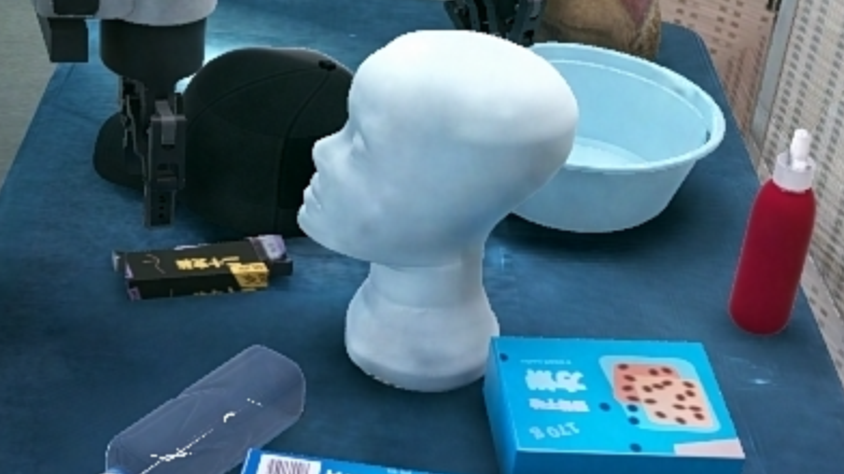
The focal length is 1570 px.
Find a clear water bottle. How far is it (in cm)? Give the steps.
Location: (227, 431)
Edges: (180, 392), (234, 465)
Span in pixels = sqrt((234 - 180)**2 + (465 - 392)**2) = 91 px
True span ~ 6.2 cm
Depth = focal length * true span / span in pixels = 1570 * 6.2 / 91 = 107.0 cm
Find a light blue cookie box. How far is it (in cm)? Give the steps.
Location: (638, 403)
Edges: (488, 421), (733, 428)
Span in pixels = sqrt((733 - 488)**2 + (428 - 421)**2) = 245 px
True span ~ 17.8 cm
Depth = focal length * true span / span in pixels = 1570 * 17.8 / 245 = 114.1 cm
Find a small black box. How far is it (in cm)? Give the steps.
Location: (209, 279)
Edges: (127, 276), (292, 260)
Span in pixels = sqrt((292 - 127)**2 + (276 - 260)**2) = 166 px
True span ~ 13.3 cm
Depth = focal length * true span / span in pixels = 1570 * 13.3 / 166 = 125.8 cm
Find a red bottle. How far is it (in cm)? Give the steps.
Location: (778, 274)
Edges: (740, 249), (803, 265)
Span in pixels = sqrt((803 - 740)**2 + (265 - 249)**2) = 65 px
True span ~ 5.3 cm
Depth = focal length * true span / span in pixels = 1570 * 5.3 / 65 = 128.0 cm
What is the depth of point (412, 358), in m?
1.197
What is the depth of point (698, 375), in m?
1.181
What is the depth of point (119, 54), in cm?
111.8
